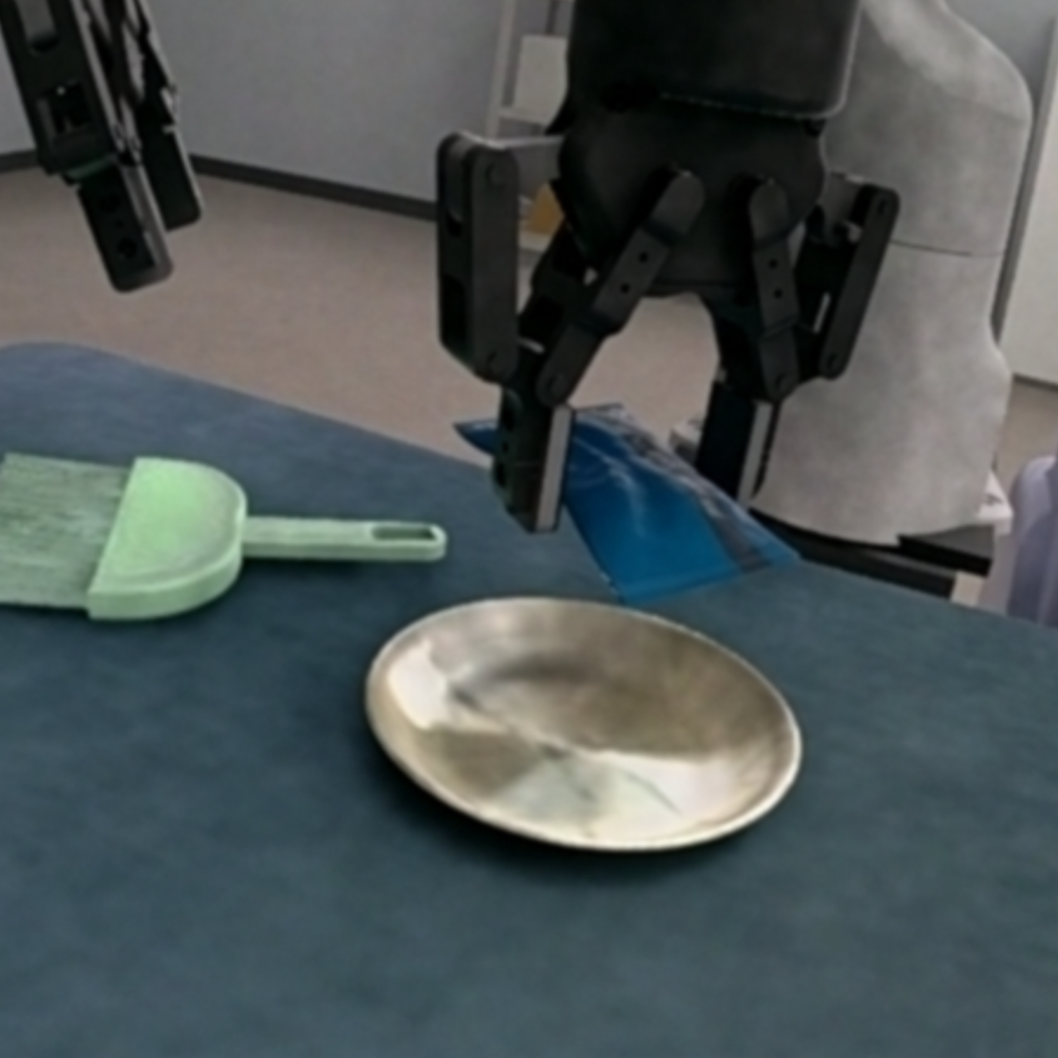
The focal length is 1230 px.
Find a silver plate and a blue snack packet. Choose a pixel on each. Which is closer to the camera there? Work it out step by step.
Silver plate: pixel (551, 752), depth ≈ 37.7 cm
Blue snack packet: pixel (629, 525), depth ≈ 32.6 cm
Comparison: 32.6 < 37.7
Answer: blue snack packet
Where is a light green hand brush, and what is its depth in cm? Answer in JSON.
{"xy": [36, 534], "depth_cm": 44.2}
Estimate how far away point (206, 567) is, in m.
0.427
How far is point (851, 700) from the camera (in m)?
0.432
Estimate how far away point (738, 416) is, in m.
0.354
